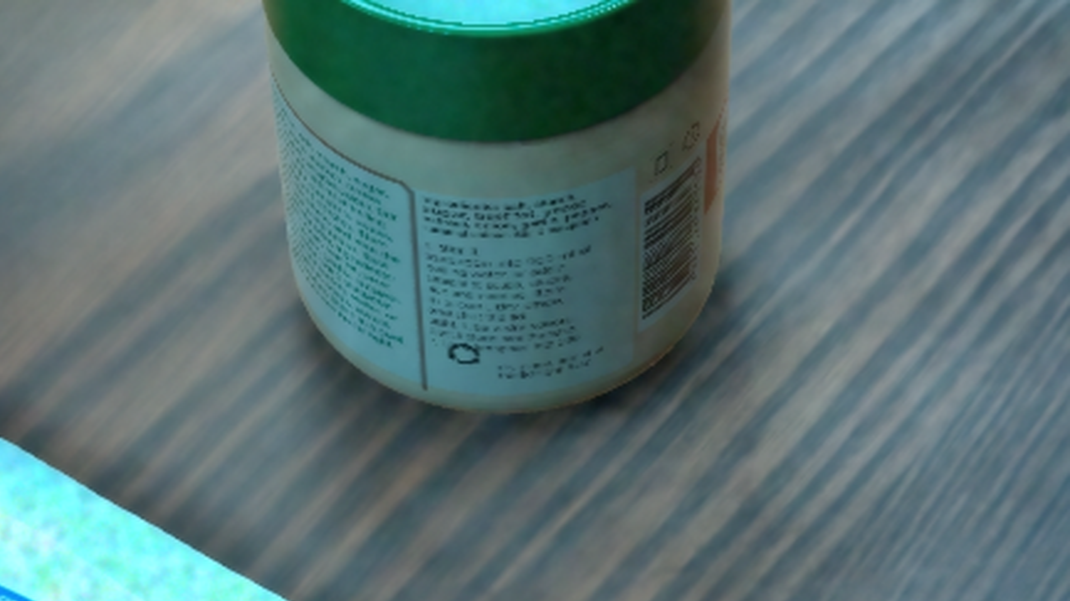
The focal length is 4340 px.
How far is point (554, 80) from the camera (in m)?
0.586
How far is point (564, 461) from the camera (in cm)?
64.2
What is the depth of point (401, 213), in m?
0.610
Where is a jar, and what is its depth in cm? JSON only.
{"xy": [609, 201], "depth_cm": 60.9}
